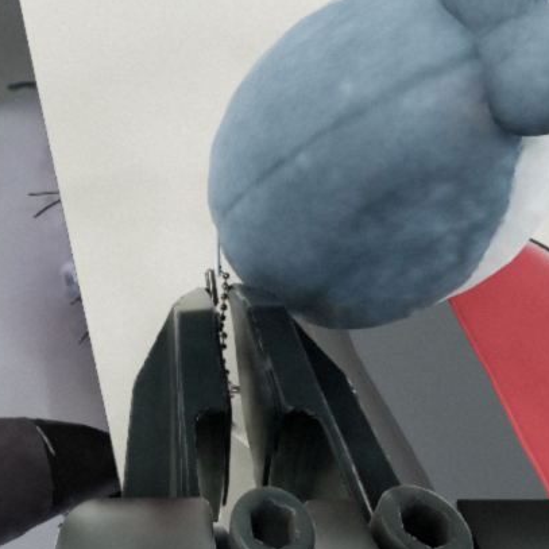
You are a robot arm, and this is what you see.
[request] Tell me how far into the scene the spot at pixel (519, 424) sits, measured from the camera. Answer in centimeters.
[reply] The spot at pixel (519, 424) sits about 12.7 centimeters away.
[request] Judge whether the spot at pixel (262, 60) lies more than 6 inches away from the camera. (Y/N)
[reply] N.
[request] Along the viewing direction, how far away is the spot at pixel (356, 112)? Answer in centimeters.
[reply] Looks like 7.1 centimeters.
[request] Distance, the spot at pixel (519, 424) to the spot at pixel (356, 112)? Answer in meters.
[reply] It's about 0.101 meters.
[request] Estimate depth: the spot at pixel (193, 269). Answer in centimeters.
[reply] Close to 16.8 centimeters.
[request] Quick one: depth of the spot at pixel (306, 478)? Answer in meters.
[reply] Its depth is about 0.062 meters.
